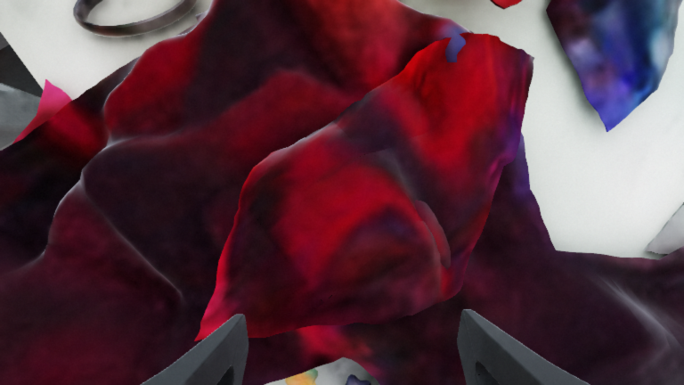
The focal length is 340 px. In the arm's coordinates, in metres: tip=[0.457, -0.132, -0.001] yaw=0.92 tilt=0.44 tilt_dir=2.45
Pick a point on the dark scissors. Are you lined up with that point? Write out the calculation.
Dark scissors: at (175, 12)
Going straight down, the gripper lands at: (348, 297)
Offset right in the image ≈ -0.121 m
Offset up in the image ≈ 0.178 m
Image right, in the arm's axes = (cos(yaw), sin(yaw)) = (cos(0.92), sin(0.92)) = (0.606, 0.796)
Image up, in the arm's axes = (-sin(yaw), cos(yaw)) = (-0.796, 0.606)
Move = offset right × image right + offset up × image up = -0.121 × (0.606, 0.796) + 0.178 × (-0.796, 0.606) = (-0.215, 0.012) m
New position = tip + move = (0.457, -0.132) + (-0.215, 0.012) = (0.242, -0.120) m
Distance to move = √((-0.215)² + 0.012²) = 0.215 m
Lined up (within 0.02 m)? 0.215 ≥ 0.02, so no
